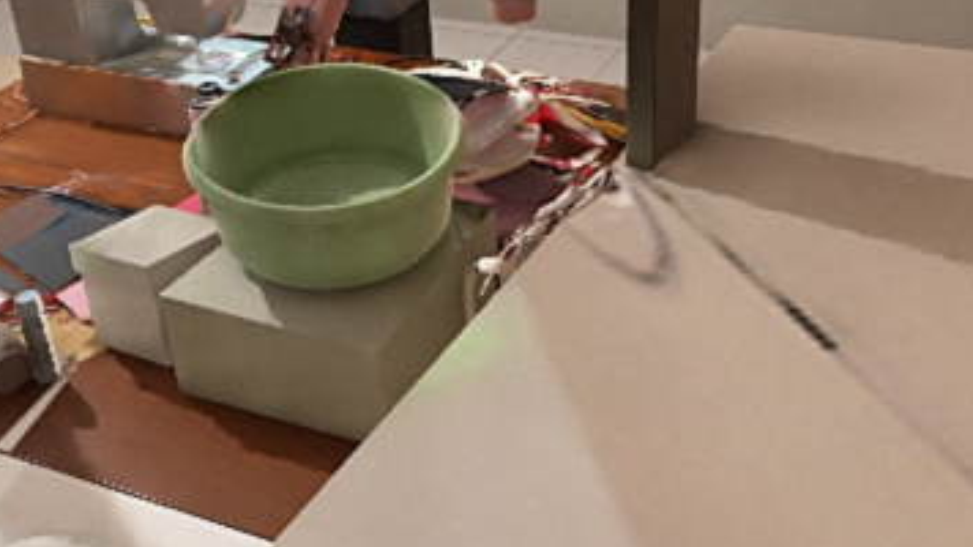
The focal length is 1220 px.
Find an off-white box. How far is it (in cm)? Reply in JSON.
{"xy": [121, 252], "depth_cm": 127.2}
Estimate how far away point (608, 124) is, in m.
1.701
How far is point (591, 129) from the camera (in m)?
1.707
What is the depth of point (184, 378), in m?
1.260
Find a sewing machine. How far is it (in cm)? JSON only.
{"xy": [105, 83], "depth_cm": 182.0}
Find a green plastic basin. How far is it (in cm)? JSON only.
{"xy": [359, 132], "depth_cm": 140.2}
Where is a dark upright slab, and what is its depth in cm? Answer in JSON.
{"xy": [665, 121], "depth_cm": 121.2}
